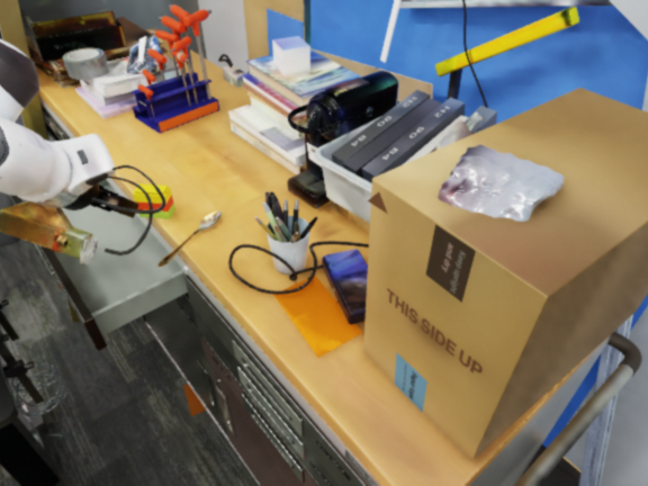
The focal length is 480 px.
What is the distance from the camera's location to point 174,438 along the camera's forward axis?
5.285 feet

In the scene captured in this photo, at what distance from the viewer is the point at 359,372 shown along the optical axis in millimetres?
708

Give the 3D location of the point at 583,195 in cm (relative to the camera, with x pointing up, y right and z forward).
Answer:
(5.1, 27.9, 51.1)

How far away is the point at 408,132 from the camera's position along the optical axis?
895 millimetres

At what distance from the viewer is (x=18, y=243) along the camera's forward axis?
2.340m

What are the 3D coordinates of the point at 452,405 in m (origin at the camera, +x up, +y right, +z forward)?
(-0.200, 0.159, 0.589)

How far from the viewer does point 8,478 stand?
151.3 cm

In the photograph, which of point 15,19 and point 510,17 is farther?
point 15,19

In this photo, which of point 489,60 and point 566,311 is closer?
point 566,311

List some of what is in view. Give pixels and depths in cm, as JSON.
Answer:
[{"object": "orange paper", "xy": [316, 322], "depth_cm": 77.7}, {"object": "pen cup", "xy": [294, 258], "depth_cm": 82.7}, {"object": "cardboard box", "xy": [610, 204], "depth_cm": 49.9}, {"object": "white box", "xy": [291, 55], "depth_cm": 105.5}, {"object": "white book", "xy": [285, 141], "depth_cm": 109.7}]

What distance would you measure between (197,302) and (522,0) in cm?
89.7

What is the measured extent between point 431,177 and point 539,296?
0.186 meters

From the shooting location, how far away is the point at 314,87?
104.1 cm

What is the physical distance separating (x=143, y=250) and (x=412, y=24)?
91.4 cm

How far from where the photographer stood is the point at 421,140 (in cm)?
87.9

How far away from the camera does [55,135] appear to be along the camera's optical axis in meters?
1.552

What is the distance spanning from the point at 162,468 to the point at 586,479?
123.8 cm

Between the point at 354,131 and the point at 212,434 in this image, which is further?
the point at 212,434
